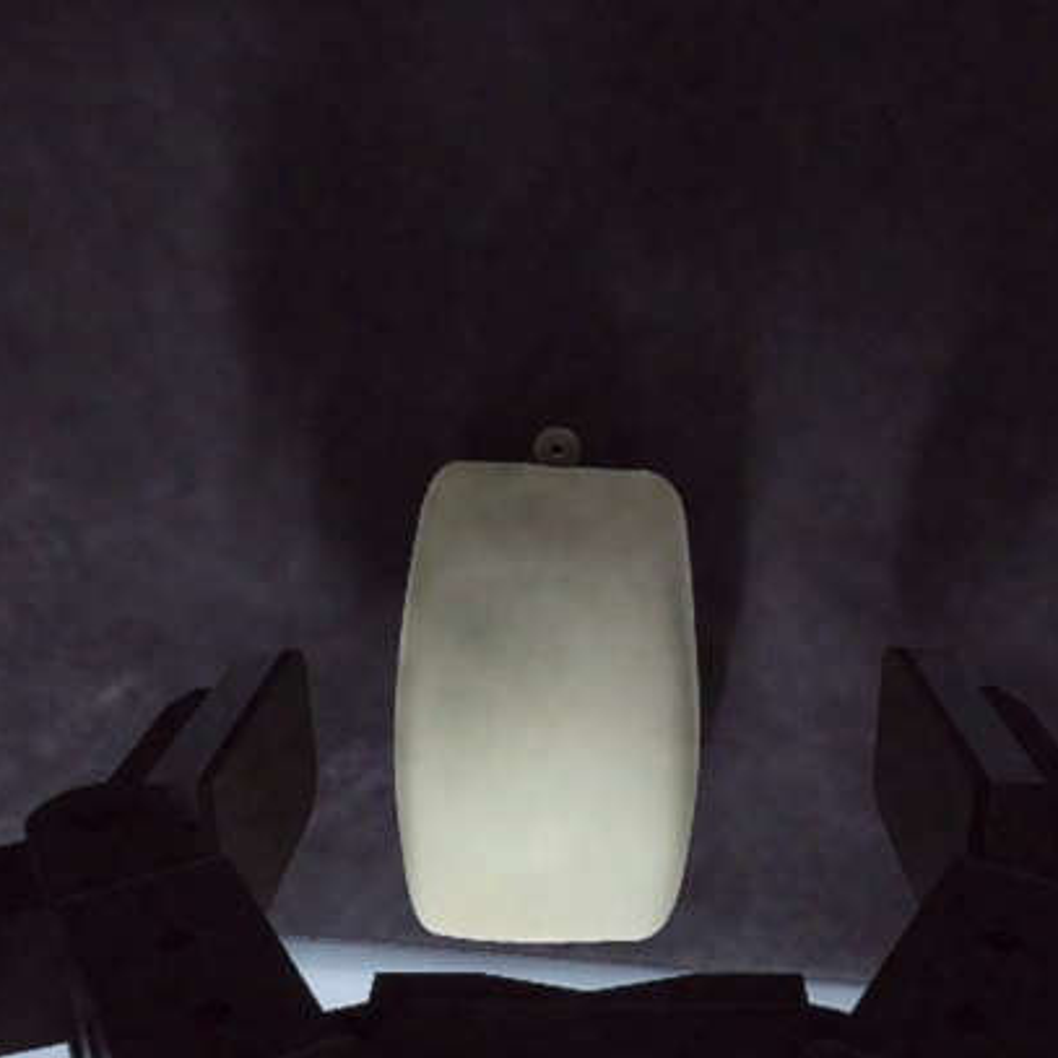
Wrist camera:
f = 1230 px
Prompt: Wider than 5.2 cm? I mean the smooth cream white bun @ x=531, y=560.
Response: No

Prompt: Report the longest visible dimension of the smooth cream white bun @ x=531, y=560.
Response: Roughly 6.4 cm

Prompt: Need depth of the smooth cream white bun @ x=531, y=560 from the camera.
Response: Roughly 14.2 cm

